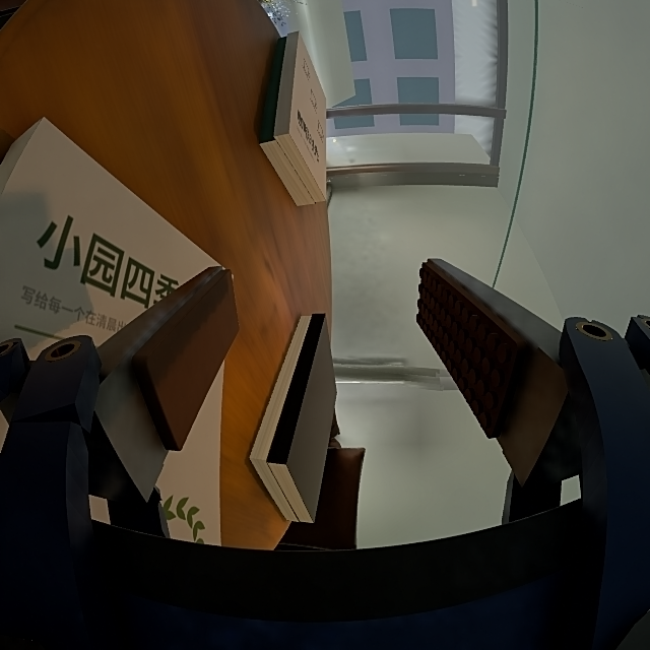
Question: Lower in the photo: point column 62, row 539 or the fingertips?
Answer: point column 62, row 539

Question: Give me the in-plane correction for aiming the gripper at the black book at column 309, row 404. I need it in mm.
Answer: 15 to the left and 193 down

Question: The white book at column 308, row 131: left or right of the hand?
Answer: left

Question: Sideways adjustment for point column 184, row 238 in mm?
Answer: 70 to the left

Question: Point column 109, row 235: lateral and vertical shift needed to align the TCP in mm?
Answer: 80 to the left and 22 up

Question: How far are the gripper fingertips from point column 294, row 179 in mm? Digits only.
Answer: 315

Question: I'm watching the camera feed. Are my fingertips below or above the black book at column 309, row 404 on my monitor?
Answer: above

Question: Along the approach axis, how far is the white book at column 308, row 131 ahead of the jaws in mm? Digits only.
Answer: 311

